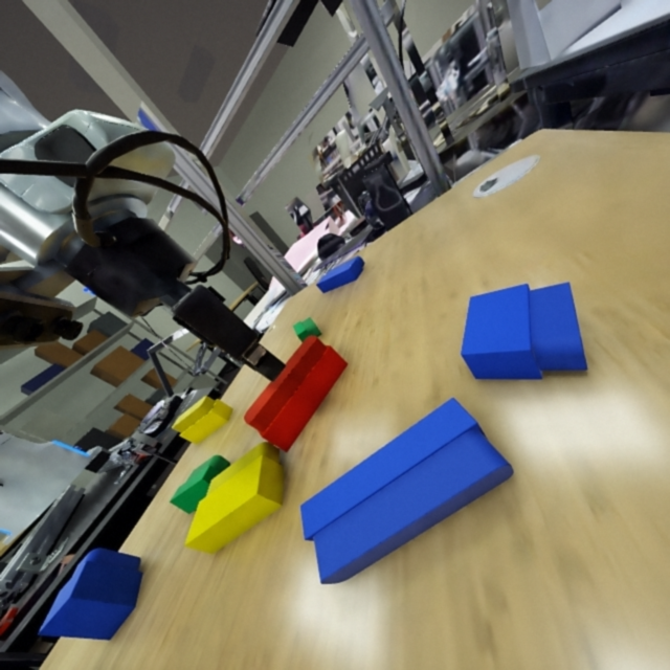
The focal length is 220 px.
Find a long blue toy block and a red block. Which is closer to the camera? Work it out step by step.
Long blue toy block: pixel (352, 521), depth ≈ 13.0 cm
Red block: pixel (287, 417), depth ≈ 25.1 cm
Depths: 13.0 < 25.1
Closer: long blue toy block
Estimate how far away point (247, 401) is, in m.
0.43
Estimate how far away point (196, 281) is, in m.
0.26
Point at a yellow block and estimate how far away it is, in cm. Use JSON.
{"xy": [248, 479], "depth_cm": 21.2}
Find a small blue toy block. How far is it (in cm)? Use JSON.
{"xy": [499, 343], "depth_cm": 14.4}
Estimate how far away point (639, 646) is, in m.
0.07
